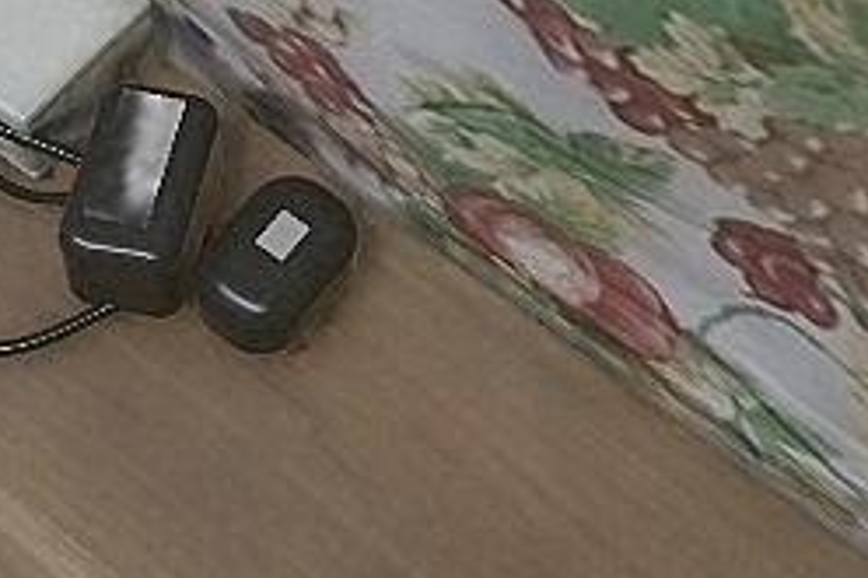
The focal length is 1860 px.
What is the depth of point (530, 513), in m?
0.653
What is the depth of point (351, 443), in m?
0.662
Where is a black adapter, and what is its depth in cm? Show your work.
Pixel: (288, 222)
Edges: (214, 332), (337, 196)
Span in the image = √((337 − 214)² + (332 − 196)²) = 183 px
Real span ≈ 6.5 cm
Depth = focal length × real span ÷ span in the image = 1860 × 6.5 ÷ 183 = 66.1 cm
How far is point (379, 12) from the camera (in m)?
0.580
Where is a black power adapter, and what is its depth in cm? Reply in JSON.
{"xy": [124, 267], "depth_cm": 64.2}
